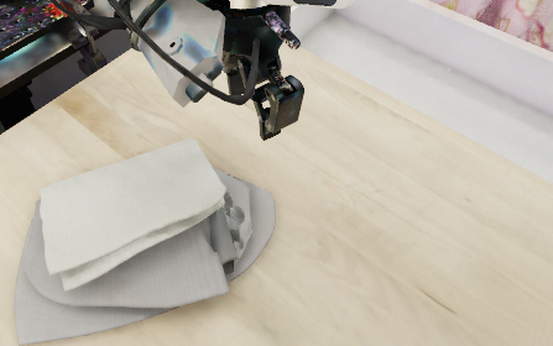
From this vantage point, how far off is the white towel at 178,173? 53.4cm.
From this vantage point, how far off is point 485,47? 90.6cm.
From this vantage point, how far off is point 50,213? 52.2cm.
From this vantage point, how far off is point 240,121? 65.9cm.
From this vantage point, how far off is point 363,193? 60.9cm.
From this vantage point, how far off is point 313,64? 73.0cm.
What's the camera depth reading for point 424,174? Its depth is about 63.0cm.
